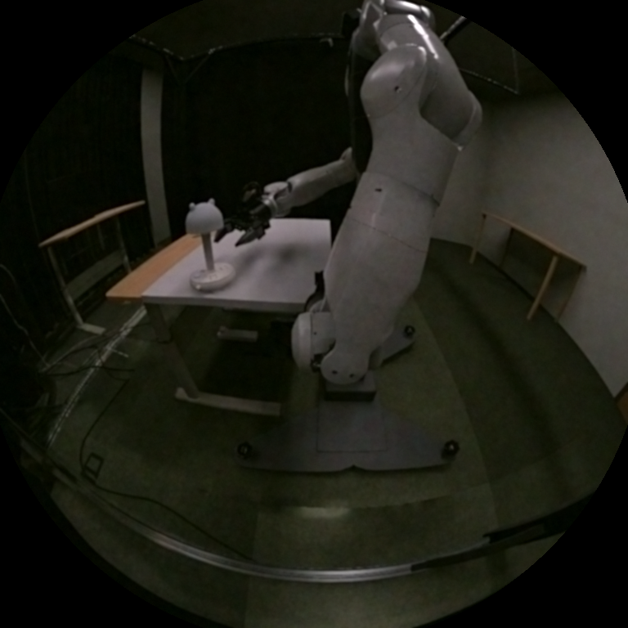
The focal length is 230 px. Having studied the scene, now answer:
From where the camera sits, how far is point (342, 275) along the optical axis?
0.195 metres

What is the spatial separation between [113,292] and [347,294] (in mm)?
758

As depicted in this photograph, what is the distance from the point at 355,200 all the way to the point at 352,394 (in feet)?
2.569

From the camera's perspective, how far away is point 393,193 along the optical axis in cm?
16.4

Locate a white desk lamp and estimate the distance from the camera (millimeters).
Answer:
[206, 220], 417 millimeters

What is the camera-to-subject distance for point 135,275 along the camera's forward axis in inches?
24.86

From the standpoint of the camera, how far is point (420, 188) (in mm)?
157

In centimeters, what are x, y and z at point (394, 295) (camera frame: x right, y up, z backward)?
(7.1, 1.6, -19.4)

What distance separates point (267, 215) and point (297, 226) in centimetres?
41.2

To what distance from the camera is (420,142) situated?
13.8 cm

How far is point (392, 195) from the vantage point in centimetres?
16.5

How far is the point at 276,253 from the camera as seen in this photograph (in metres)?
0.704

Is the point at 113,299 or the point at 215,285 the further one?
the point at 113,299

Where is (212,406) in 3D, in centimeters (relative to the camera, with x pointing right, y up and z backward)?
(-43.4, -39.5, -85.7)

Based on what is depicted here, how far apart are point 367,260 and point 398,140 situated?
0.112m

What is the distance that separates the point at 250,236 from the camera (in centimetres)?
53.1

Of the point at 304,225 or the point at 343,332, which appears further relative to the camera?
the point at 304,225

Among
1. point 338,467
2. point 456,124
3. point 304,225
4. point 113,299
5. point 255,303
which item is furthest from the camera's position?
point 304,225
